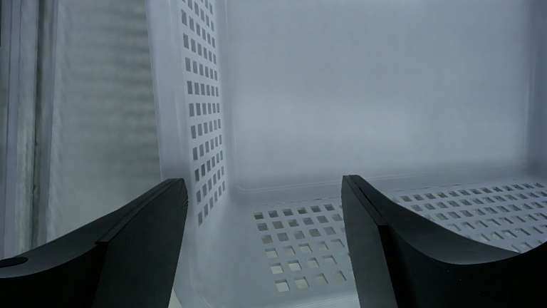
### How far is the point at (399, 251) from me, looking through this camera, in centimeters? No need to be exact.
Approximately 9 cm.

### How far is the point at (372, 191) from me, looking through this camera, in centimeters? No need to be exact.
Approximately 12 cm.

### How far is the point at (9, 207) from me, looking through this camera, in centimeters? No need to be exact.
Approximately 29 cm.

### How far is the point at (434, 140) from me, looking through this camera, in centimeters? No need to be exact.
Approximately 32 cm.

